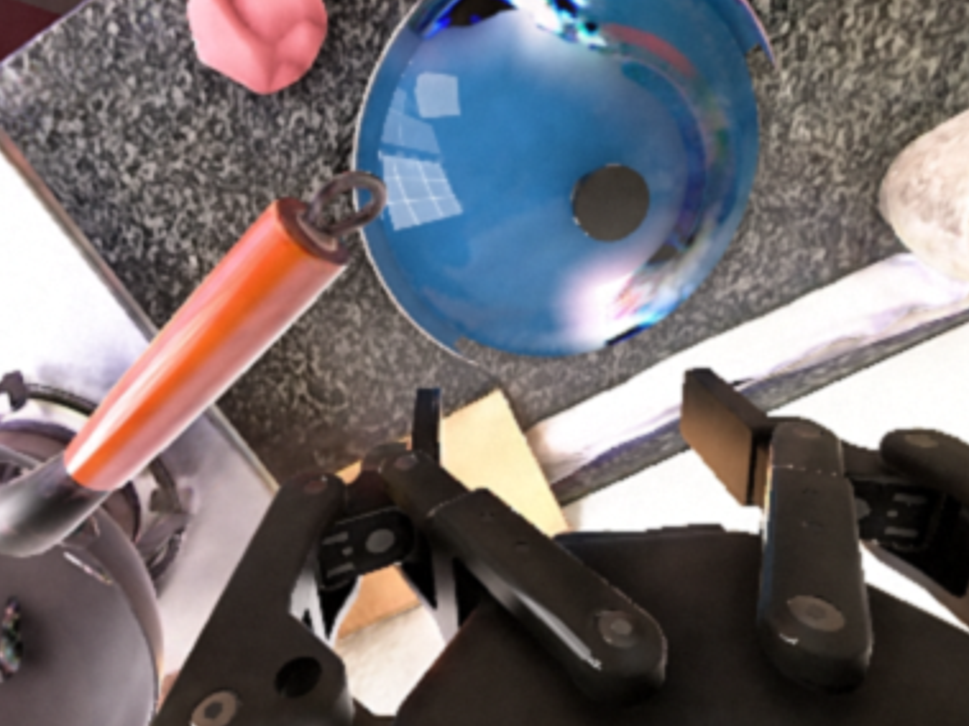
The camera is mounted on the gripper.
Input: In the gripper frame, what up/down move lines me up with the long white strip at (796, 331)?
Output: Down by 7.1 cm
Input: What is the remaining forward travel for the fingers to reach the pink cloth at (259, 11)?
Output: 26.6 cm
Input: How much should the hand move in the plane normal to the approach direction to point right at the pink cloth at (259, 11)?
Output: Left by 15.5 cm, then up by 15.3 cm
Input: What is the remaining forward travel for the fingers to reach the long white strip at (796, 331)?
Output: 27.3 cm
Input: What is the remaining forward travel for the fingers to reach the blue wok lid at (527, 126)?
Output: 23.5 cm
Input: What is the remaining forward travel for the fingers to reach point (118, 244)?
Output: 29.1 cm
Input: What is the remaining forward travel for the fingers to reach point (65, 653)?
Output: 14.8 cm
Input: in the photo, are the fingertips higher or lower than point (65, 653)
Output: Higher
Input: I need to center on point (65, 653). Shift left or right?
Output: Left
